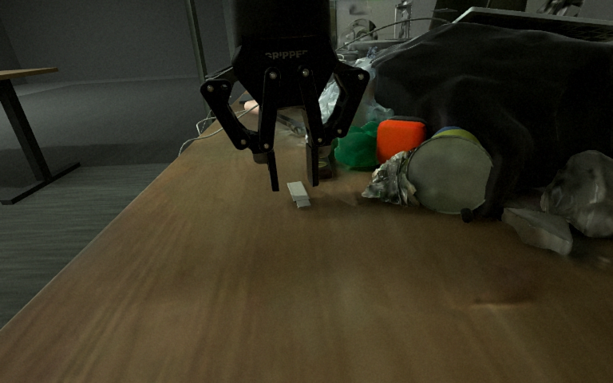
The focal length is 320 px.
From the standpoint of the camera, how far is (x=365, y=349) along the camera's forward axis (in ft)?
0.532

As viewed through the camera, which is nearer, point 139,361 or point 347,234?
point 139,361

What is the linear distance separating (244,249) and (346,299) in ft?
0.294

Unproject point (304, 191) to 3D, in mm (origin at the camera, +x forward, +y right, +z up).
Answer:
(321, -2, 0)

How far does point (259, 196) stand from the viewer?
0.324m

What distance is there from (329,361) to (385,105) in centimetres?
31.3

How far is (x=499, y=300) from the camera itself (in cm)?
18.6

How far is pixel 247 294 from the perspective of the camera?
202 millimetres

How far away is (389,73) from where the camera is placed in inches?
14.72

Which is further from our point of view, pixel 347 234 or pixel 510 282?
pixel 347 234

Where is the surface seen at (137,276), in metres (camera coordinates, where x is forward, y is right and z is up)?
(0.223, -0.116, -0.059)

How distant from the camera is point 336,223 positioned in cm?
27.1

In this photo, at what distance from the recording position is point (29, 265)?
1421 millimetres

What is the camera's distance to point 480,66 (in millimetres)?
330

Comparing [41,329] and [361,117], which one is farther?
[361,117]

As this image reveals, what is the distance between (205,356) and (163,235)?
0.133m

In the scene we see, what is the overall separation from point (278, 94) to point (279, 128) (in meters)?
0.299
